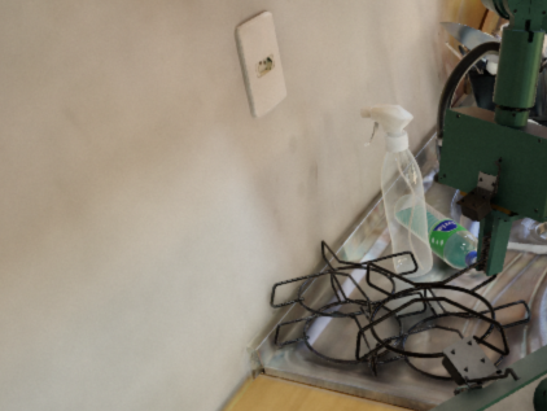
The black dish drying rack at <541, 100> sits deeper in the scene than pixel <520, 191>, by 66.4 cm.
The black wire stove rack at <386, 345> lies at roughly 81.8 cm from the camera.
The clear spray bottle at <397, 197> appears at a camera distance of 109.8 cm.
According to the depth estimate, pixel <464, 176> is 86.6 cm from the camera.
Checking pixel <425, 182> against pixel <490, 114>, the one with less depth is pixel <490, 114>.
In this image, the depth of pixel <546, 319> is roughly 101.4 cm.
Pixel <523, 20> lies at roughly 78.1 cm from the camera.
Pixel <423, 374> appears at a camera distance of 96.2 cm.
